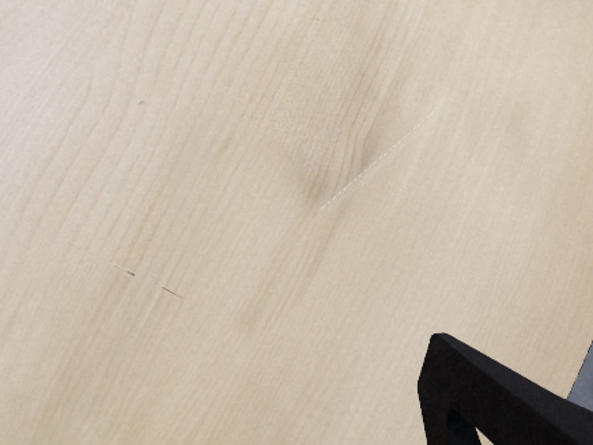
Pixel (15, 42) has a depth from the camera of 26.4 cm.
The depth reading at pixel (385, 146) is 29.0 cm.
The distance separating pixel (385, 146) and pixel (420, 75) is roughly 3.9 cm.
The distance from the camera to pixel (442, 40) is 30.1 cm.
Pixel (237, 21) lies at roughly 28.4 cm from the camera.
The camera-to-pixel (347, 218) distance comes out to 28.4 cm.
